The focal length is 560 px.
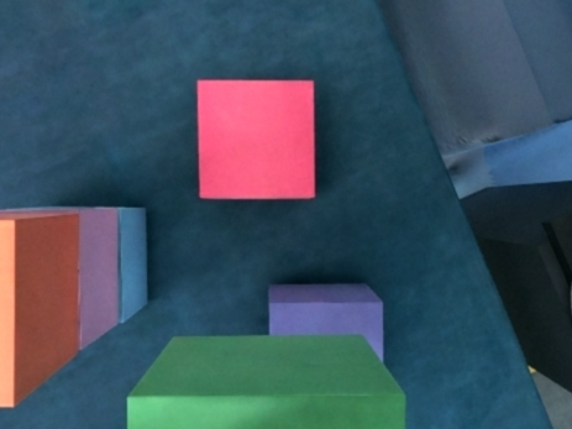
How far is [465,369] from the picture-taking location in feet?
1.369

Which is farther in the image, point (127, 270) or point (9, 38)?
point (9, 38)

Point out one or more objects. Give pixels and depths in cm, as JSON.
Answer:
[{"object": "mauve cube", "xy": [100, 317], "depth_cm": 30.8}, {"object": "light blue cube", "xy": [136, 224], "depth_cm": 38.2}, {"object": "pink cube", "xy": [247, 135], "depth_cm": 34.1}]

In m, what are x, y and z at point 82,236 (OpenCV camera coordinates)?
(-0.102, 0.011, 0.279)

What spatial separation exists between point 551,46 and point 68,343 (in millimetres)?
457

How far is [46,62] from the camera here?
16.00 inches

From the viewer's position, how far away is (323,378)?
0.158 meters

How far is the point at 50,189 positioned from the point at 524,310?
40.9 cm

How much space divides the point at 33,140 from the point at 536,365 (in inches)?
18.91

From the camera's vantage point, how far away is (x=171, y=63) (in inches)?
16.08

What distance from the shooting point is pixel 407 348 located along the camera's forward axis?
0.416 meters

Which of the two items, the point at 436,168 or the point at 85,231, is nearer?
the point at 85,231

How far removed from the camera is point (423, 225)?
1.361 feet

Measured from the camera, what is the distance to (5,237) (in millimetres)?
205

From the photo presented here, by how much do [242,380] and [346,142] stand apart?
279 mm

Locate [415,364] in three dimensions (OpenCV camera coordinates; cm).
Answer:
(9.6, 11.0, 41.6)

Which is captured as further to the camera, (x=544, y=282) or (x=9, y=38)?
(x=544, y=282)

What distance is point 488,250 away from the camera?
0.526m
